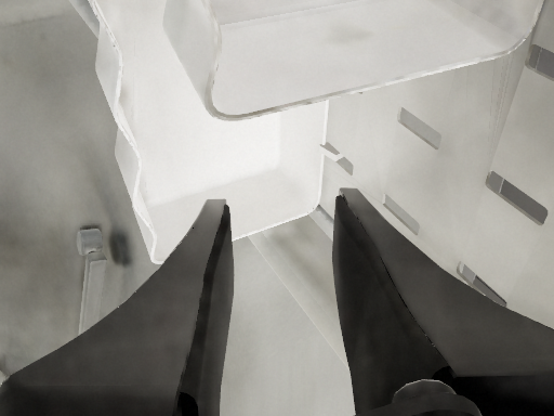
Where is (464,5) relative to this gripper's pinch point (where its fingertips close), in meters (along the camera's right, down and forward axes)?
(0.049, -0.058, 0.019)

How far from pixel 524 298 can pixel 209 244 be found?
0.114m

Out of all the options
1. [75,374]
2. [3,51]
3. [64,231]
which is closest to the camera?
[75,374]

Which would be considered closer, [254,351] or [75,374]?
[75,374]

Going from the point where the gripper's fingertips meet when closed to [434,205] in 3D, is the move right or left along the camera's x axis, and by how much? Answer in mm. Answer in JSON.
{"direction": "right", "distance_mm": 54}

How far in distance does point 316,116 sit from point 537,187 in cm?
11.1

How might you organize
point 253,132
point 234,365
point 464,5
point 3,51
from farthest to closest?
point 234,365 > point 3,51 > point 253,132 > point 464,5

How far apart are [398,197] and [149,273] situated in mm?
948

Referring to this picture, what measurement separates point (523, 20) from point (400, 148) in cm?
7.0

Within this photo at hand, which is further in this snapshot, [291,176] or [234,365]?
[234,365]

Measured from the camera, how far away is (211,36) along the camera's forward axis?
99 mm

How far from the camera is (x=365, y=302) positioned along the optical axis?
0.310 ft

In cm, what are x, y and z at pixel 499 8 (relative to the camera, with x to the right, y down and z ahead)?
(5.7, -5.1, 13.9)

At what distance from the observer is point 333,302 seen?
257 mm

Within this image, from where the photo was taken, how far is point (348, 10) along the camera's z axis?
0.147 m

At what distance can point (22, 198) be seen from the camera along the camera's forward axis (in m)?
0.858

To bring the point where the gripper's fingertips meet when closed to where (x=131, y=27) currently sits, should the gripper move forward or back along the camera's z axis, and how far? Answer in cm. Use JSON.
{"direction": "forward", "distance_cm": 8.2}

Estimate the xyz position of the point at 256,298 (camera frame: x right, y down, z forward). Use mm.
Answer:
(-49, 223, 1330)

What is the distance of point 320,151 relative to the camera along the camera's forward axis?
244mm

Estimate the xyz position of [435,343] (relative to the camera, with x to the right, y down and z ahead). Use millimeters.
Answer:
(19, 16, 64)

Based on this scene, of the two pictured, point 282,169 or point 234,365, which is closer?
point 282,169

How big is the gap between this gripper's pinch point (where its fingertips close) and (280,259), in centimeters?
15.6

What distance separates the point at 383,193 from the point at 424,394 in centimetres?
17.4

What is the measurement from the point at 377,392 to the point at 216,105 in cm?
6.2

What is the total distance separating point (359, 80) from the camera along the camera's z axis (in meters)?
0.122

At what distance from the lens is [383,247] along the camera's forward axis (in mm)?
94

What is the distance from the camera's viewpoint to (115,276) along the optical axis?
1.053 m
